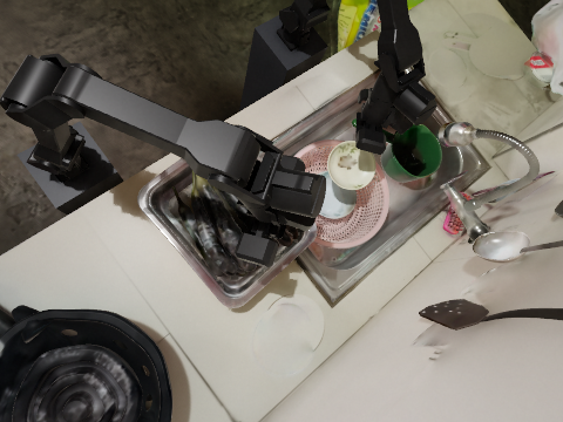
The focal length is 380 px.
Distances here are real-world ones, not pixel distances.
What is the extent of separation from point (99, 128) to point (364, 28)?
113.8cm

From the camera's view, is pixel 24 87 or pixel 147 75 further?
pixel 147 75

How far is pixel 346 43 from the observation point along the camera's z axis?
5.009 feet

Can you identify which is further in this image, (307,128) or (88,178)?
(307,128)

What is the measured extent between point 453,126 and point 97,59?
60.21 inches

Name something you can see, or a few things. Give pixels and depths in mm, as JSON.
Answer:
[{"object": "chrome tap", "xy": [458, 138], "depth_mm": 705}, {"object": "black slotted spatula", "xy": [447, 314], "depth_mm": 577}, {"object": "metal ladle", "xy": [504, 247], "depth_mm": 617}]

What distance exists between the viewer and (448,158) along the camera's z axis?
105.1cm

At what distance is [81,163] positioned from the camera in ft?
2.645

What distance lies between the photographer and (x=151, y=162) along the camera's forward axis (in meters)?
1.596

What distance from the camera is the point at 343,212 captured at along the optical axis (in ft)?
3.299

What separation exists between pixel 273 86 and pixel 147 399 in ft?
2.707

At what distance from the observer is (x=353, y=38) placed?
1.491 m

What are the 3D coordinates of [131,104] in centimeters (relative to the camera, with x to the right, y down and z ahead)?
(-16.7, -11.9, 42.7)

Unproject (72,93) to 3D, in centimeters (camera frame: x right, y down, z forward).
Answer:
(-22.3, -12.6, 40.8)

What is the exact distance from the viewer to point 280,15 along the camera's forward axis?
2.958ft

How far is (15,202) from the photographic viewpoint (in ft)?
4.806

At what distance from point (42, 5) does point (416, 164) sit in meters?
1.691

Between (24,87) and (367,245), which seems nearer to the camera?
(24,87)
